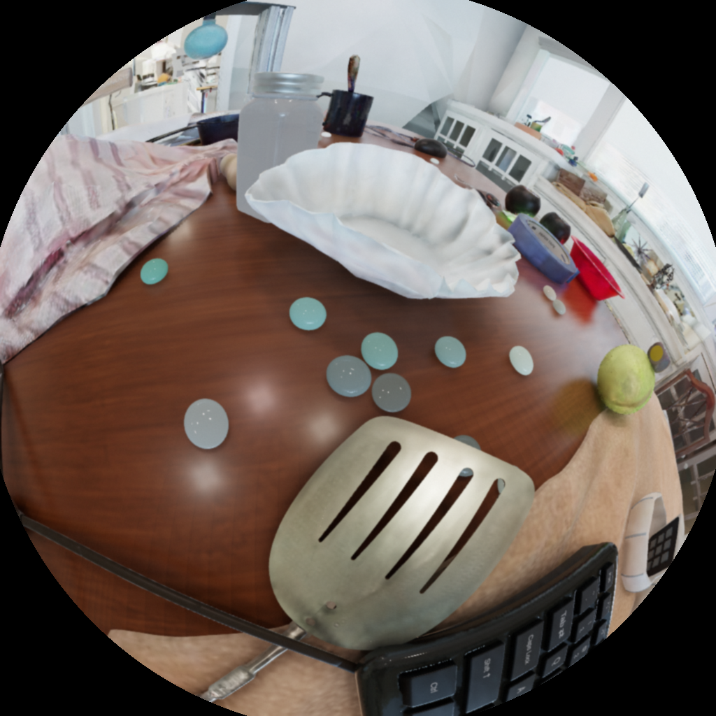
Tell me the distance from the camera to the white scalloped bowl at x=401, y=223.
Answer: 19.5 centimeters
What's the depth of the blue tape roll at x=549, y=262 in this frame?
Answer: 23.7 centimeters
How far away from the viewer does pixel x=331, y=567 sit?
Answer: 6.5 centimeters
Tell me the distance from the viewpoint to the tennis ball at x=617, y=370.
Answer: 13.8 centimeters
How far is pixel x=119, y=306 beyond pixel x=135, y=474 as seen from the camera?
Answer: 3.2 centimeters
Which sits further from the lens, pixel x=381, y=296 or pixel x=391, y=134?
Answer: Pixel x=391, y=134
